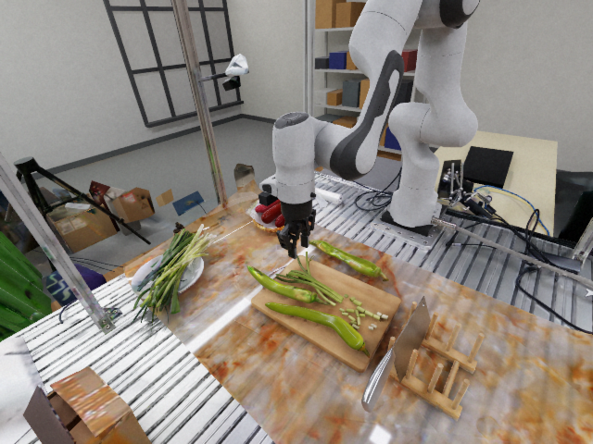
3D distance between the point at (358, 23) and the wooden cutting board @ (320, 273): 0.622 metres
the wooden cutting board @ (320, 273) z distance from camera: 0.856 metres
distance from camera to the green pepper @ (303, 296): 0.750 metres
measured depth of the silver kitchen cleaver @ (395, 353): 0.570 metres
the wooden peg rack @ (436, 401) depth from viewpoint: 0.551 metres
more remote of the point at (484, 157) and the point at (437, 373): the point at (484, 157)
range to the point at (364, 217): 1.128 metres
